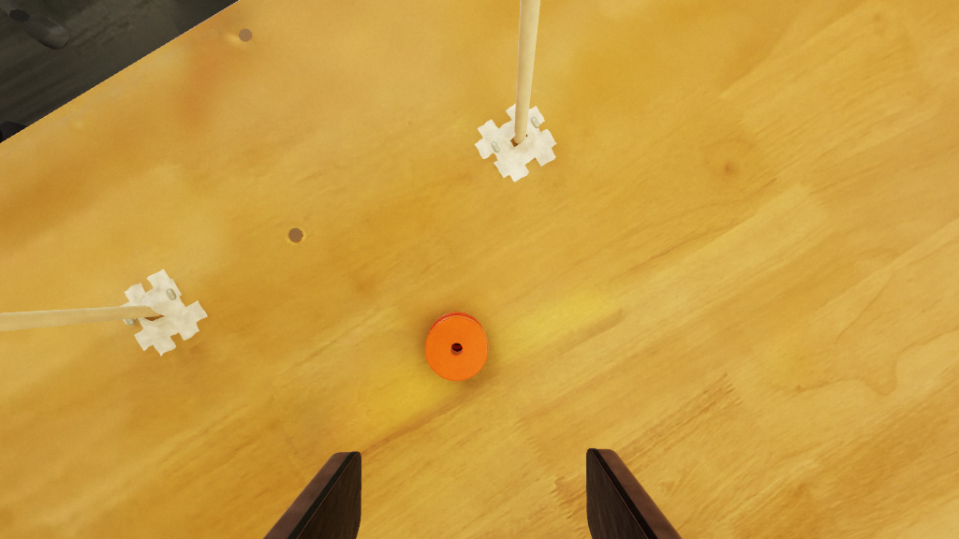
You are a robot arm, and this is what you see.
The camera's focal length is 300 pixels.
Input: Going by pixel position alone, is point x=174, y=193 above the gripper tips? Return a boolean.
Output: True.
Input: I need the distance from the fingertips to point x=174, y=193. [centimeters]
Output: Around 24.6 cm.
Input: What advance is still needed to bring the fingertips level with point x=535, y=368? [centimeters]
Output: Around 10.7 cm.
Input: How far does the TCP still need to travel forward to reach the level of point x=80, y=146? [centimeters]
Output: Around 10.4 cm.
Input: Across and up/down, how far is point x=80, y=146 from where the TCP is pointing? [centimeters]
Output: Left 25.4 cm; up 13.9 cm.
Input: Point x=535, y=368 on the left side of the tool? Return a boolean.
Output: False
